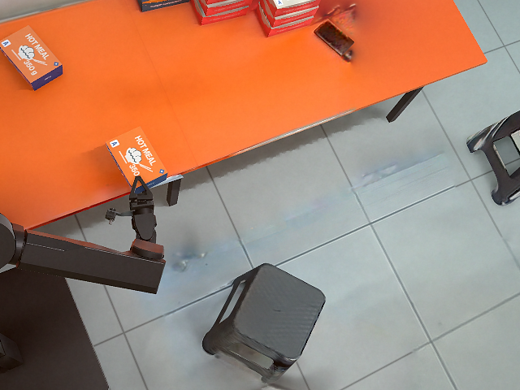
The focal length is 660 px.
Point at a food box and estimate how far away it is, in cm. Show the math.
Location: (132, 144)
Opposite edges: (121, 134), (152, 186)
Apparent size = √((152 - 121)² + (186 - 134)²) = 61 px
Actual size ≈ 17.9 cm
Depth = focal length · actual size / apparent size = 660 · 17.9 / 61 = 193.7 cm
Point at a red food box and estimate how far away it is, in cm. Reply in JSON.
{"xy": [266, 25], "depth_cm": 234.9}
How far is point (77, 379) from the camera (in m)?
2.368
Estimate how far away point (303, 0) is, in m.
2.243
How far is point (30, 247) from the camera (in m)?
1.484
